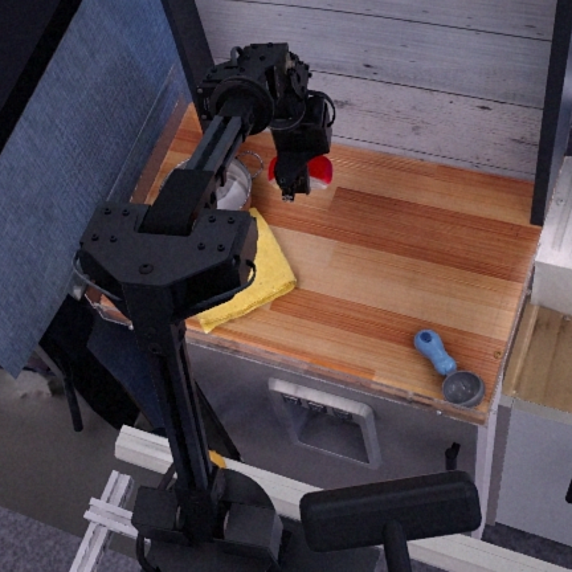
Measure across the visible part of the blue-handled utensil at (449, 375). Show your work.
Actual size ~ 8.1 cm
Endpoints: (414, 340), (479, 404)
Size in pixels = sqrt((479 - 414)**2 + (404 - 340)**2) = 91 px
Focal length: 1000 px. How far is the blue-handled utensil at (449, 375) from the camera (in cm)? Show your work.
Depth = focal length * actual size / size in pixels = 1000 * 8.1 / 91 = 89.0 cm
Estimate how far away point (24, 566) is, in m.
1.56
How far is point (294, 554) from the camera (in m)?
0.86
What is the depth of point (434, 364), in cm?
89.9
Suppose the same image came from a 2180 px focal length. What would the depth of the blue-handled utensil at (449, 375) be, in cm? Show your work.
Depth = focal length * actual size / size in pixels = 2180 * 8.1 / 91 = 194.0 cm
